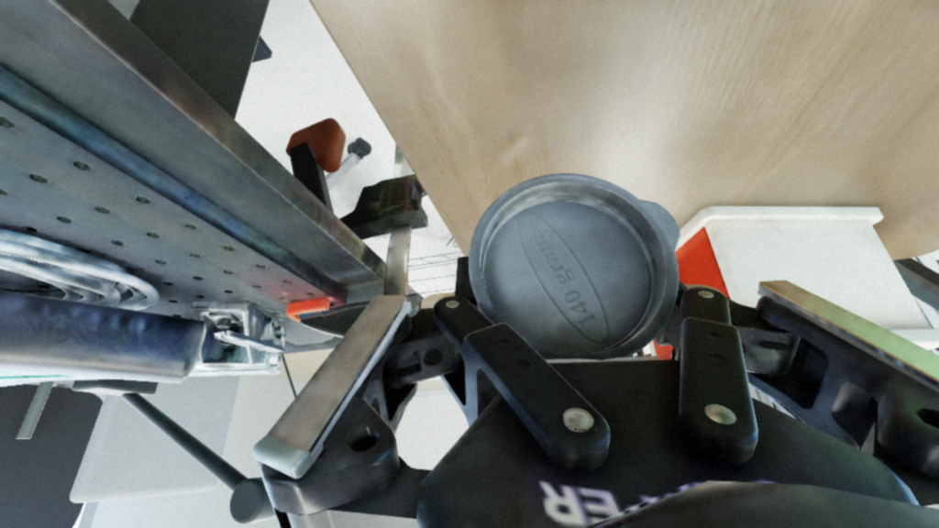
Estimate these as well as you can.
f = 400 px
For the TCP to reach the black cylinder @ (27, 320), what translation is needed in the TCP frame? (Unit: cm) Reply in plain English.
To get to the black cylinder: 27.3 centimetres left, 4.4 centimetres down and 2.8 centimetres forward.
